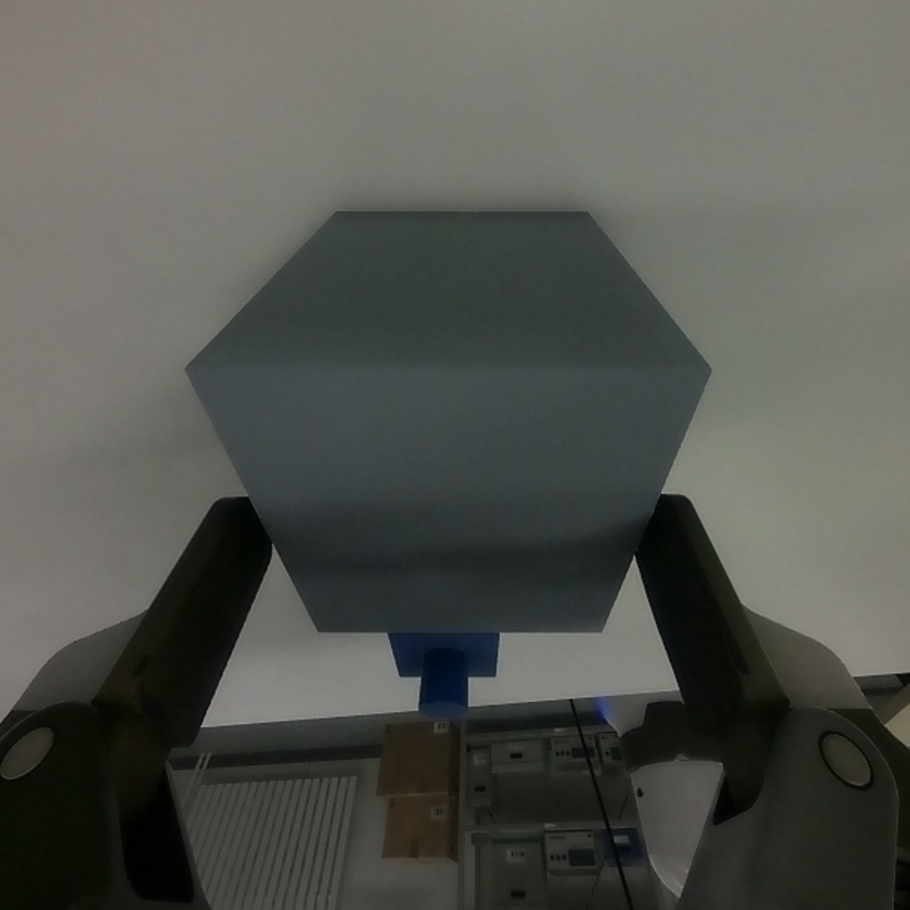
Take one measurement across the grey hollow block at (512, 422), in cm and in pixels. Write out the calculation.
Actual span ≈ 8.0 cm
Endpoints: (211, 422), (691, 422)
Span in the image = 691 - 211 = 480 px
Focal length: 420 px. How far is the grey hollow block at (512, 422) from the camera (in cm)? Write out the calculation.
Depth = focal length · actual span / span in the image = 420 · 8.0 / 480 = 7.0 cm
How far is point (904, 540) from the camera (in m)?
0.247
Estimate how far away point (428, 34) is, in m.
0.109
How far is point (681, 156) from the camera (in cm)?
12.6
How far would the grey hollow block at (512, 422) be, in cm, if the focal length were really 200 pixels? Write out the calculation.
Depth = focal length · actual span / span in the image = 200 · 8.0 / 480 = 3.3 cm
